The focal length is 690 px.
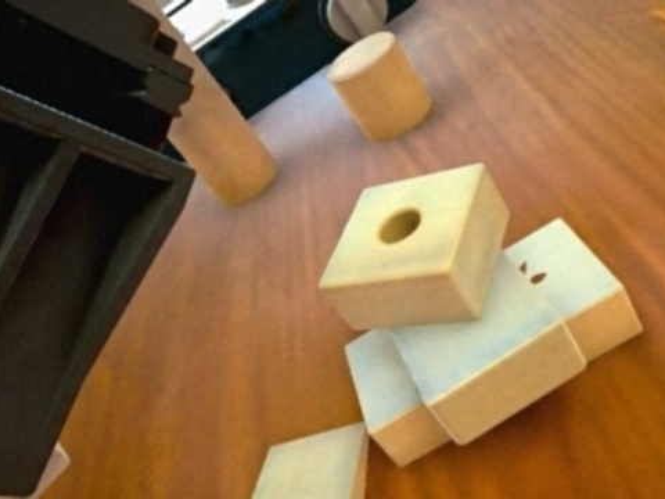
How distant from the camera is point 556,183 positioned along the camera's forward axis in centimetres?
19.4

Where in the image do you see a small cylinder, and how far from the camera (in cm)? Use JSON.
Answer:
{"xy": [383, 108], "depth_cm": 25.6}

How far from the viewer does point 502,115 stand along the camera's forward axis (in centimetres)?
23.5

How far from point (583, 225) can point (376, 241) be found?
67 millimetres

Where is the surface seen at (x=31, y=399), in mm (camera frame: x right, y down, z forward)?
(-63, 31, 146)

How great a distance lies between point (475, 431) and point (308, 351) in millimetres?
81

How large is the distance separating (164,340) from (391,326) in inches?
5.26

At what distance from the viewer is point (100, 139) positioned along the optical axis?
0.414 ft

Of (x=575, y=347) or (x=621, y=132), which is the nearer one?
(x=575, y=347)

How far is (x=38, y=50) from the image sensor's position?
135 mm

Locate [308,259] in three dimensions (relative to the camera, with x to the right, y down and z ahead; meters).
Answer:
(-0.008, 0.004, 0.237)

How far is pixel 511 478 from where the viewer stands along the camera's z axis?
0.14 meters

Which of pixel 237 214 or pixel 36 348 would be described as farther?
pixel 237 214

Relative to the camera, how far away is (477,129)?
23.7cm

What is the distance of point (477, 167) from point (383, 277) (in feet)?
0.10

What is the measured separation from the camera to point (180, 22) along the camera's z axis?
0.44m

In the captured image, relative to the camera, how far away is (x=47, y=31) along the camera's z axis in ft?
0.52

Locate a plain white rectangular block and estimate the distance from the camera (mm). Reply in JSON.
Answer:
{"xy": [514, 326], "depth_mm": 124}

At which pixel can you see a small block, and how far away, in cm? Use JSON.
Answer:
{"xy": [387, 265], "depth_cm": 13.2}
